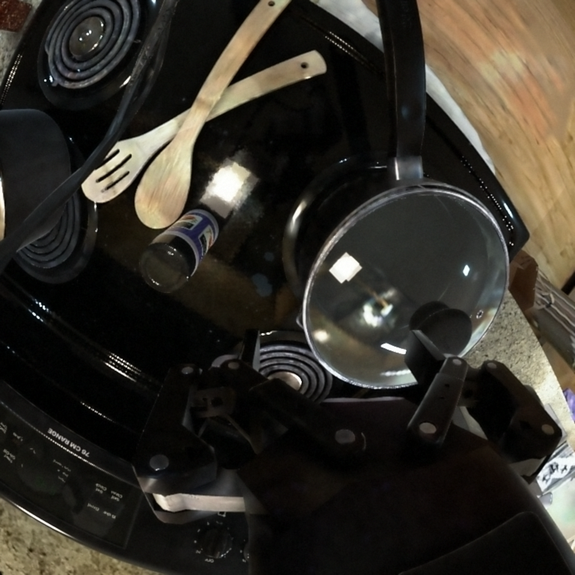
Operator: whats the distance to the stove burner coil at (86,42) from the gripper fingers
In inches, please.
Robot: 15.7
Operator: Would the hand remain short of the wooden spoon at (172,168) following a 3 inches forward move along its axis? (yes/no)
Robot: Yes
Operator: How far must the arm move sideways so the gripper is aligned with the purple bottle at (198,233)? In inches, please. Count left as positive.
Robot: +4.2
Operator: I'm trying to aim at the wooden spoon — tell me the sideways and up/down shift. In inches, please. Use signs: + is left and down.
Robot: +5.7, -4.8
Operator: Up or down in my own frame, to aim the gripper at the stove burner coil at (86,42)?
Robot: up
